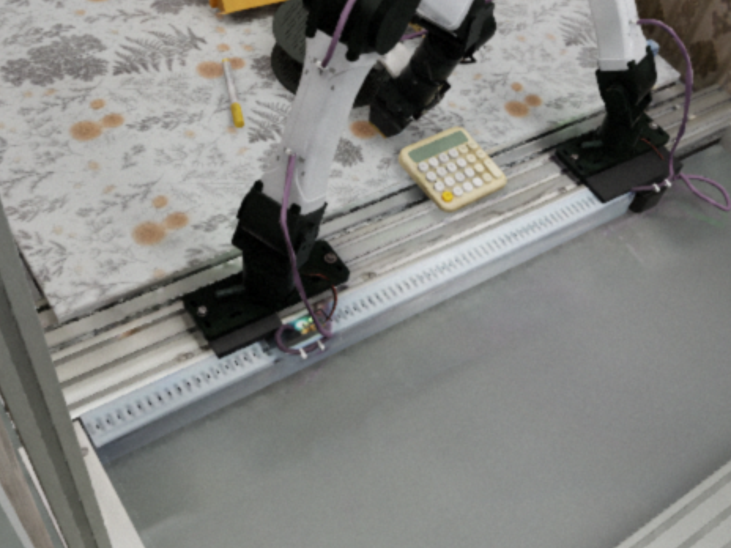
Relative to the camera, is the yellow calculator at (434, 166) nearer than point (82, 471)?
no
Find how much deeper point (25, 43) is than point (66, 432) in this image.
74.6 centimeters
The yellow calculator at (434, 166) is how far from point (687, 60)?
38.0 centimeters
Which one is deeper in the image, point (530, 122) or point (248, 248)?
point (530, 122)
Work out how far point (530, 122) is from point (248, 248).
56.9 centimeters
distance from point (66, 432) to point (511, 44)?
112.4 centimeters
